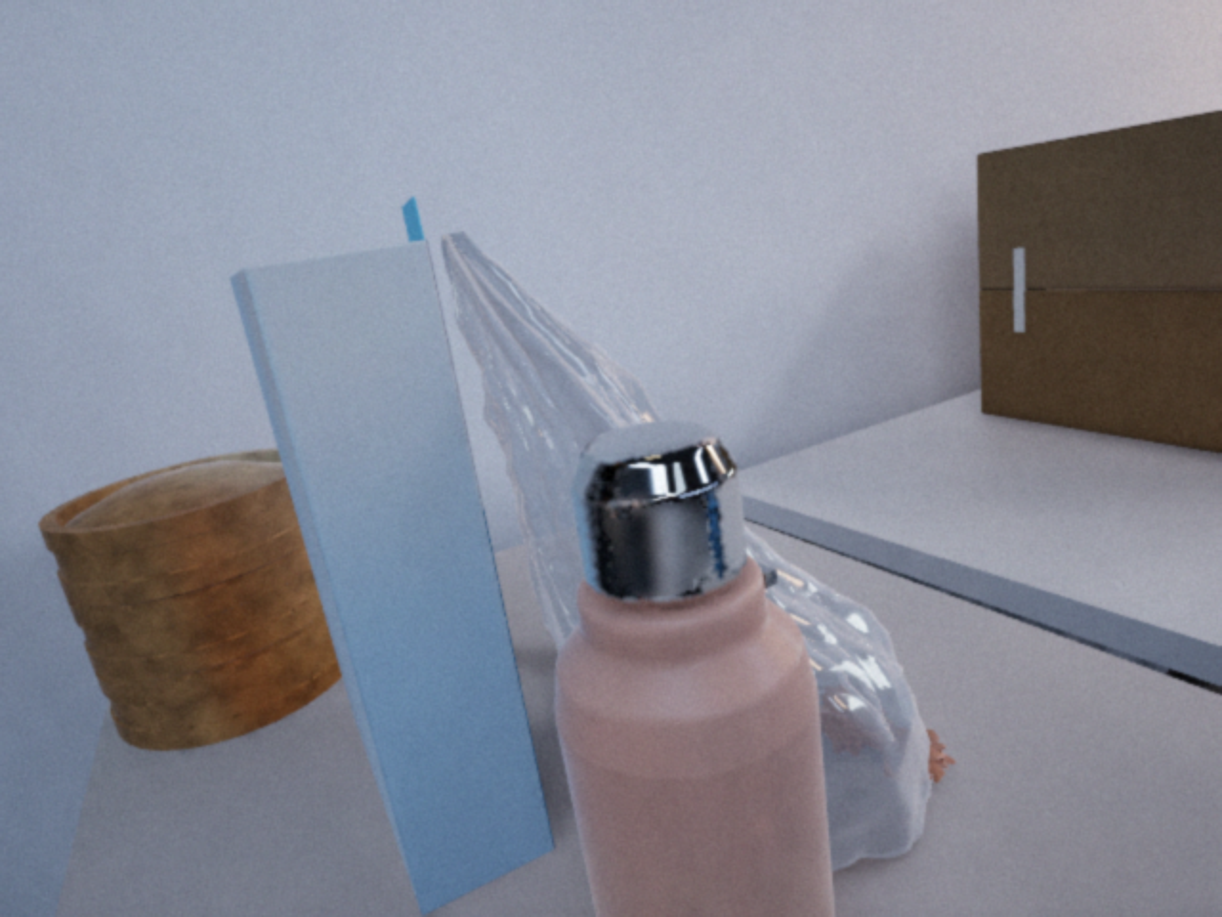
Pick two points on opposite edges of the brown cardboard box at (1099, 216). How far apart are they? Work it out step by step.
Real size ≈ 13.9 cm
Edges: (1099, 131), (1100, 288)
Apparent size = √((1100 − 1099)² + (288 − 131)²) = 157 px
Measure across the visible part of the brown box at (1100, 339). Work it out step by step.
Real size ≈ 14.1 cm
Edges: (1100, 288), (1100, 433)
Apparent size = 433 − 288 = 145 px
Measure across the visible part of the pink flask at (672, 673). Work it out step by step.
Real size ≈ 7.6 cm
Edges: (555, 683), (811, 663)
Apparent size = √((811 − 555)² + (683 − 663)²) = 257 px
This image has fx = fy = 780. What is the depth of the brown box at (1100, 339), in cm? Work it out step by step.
Distance = focal length × real size ÷ apparent size = 780 × 14.1 ÷ 145 = 75.8 cm
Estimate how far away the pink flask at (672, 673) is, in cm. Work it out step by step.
Distance = focal length × real size ÷ apparent size = 780 × 7.6 ÷ 257 = 23.1 cm
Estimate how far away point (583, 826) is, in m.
0.242
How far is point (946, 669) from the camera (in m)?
0.443
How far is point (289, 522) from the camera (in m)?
0.497
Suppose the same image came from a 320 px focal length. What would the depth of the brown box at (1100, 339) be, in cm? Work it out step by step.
Distance = focal length × real size ÷ apparent size = 320 × 14.1 ÷ 145 = 31.1 cm
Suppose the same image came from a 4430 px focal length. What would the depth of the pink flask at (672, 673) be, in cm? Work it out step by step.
Distance = focal length × real size ÷ apparent size = 4430 × 7.6 ÷ 257 = 131.0 cm
